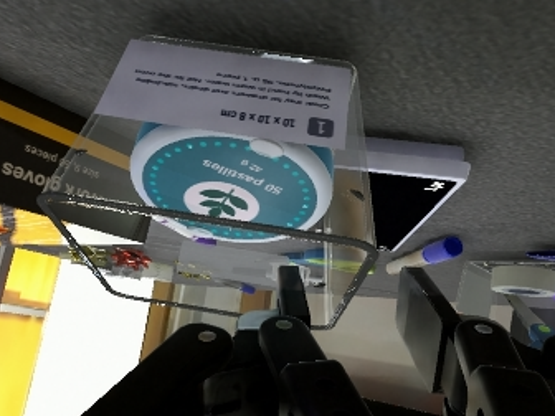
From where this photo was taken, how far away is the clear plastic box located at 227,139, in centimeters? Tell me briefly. About 15.9 centimetres.
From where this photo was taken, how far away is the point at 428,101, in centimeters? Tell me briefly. About 21.1 centimetres.
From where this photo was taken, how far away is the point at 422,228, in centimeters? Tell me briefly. About 41.1 centimetres.
